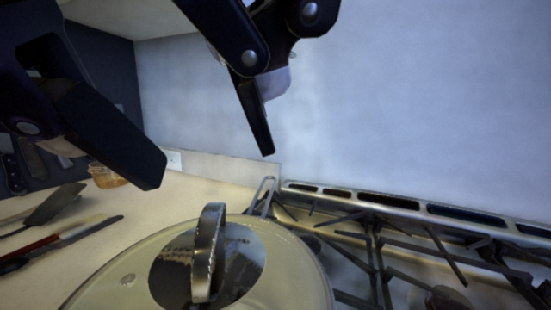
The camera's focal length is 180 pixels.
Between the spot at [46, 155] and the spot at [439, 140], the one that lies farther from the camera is the spot at [46, 155].
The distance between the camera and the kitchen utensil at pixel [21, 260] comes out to 31 cm.
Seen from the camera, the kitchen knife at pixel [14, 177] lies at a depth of 52 cm.
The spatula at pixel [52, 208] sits 44 cm from the camera.
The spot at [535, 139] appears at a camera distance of 38 cm.
